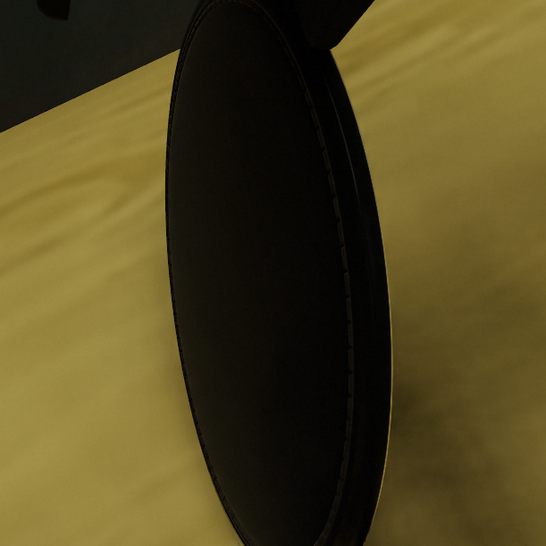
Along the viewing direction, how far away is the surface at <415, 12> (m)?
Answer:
0.309 m
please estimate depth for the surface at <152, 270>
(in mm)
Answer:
226 mm
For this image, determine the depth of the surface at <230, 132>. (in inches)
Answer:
5.1 in
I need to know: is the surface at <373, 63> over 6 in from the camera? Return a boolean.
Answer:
True
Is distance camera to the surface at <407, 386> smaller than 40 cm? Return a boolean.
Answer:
True
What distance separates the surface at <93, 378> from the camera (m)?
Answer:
0.201 m
